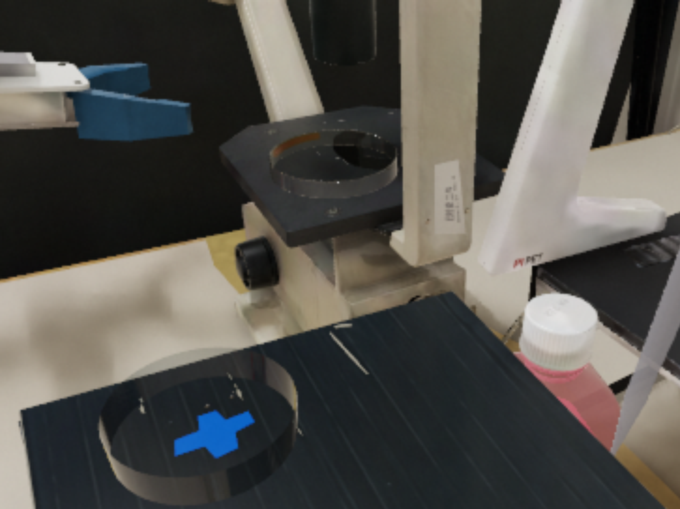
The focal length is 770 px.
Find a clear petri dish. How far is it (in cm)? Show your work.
Pixel: (206, 433)
Endpoints: (99, 426), (297, 426)
Size in the image = 297 - 99 = 198 px
Actual size ≈ 9.4 cm
Depth = focal length · actual size / size in the image = 770 · 9.4 / 198 = 36.6 cm
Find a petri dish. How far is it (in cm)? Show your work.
Pixel: (306, 159)
Endpoints: (269, 163), (396, 163)
Size in the image = 396 - 269 = 127 px
Actual size ≈ 9.1 cm
Depth = focal length · actual size / size in the image = 770 · 9.1 / 127 = 55.2 cm
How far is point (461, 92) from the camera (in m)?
0.450
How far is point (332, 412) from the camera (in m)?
0.393
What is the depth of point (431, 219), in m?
0.486
